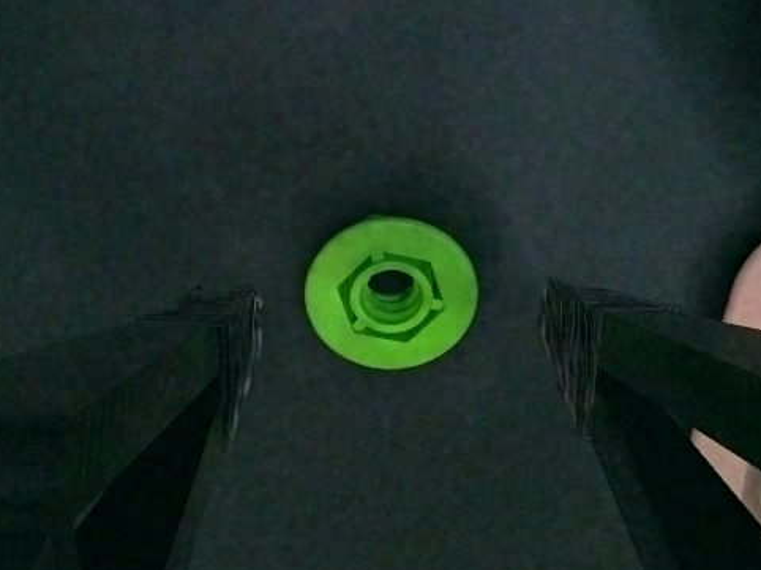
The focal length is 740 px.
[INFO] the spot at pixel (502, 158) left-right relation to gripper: Right.
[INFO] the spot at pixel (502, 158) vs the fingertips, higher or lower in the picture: Higher.
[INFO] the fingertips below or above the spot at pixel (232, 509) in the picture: Above.
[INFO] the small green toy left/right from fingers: 3 mm to the right.
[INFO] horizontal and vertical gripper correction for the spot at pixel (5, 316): 88 mm to the left, then 15 mm down.
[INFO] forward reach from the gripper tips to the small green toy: 6 mm.
